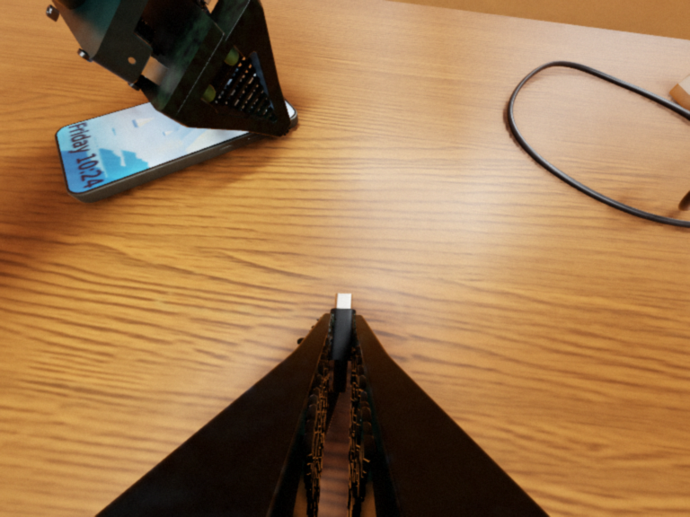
[request] Next: point (253, 37) or point (684, 75), which is closer to the camera?
[reply] point (253, 37)
[request] Work out which of point (94, 509) and point (438, 223) is closer to the camera.
[reply] point (94, 509)
[request] Based on this photo, what's the distance between point (94, 509) and point (68, 416)? Don't use digits.
[reply] thirty-nine millimetres
[request] point (68, 416) further than 200 millimetres from cam
Write 1 for yes and 0 for no.
[reply] 0
